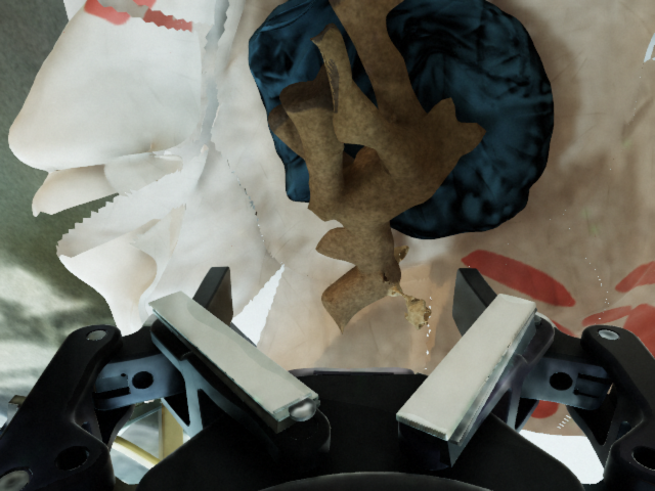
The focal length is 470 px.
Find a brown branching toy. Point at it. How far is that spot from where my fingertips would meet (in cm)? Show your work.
Where the fingertips would meet: at (341, 274), depth: about 18.9 cm
Brown branching toy: at (395, 159), depth: about 27.9 cm
Forward = object depth - fingertip depth = 27.9 - 18.9 = 9.0 cm
Right of the fingertips: about 3.5 cm
Down from the fingertips: about -6.3 cm
Total distance = sqrt(forward^2 + right^2 + down^2) = sqrt(9.0^2 + 3.5^2 + (-6.3)^2) = 11.5 cm
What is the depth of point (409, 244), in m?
0.416
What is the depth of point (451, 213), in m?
0.347
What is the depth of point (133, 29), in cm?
25.3
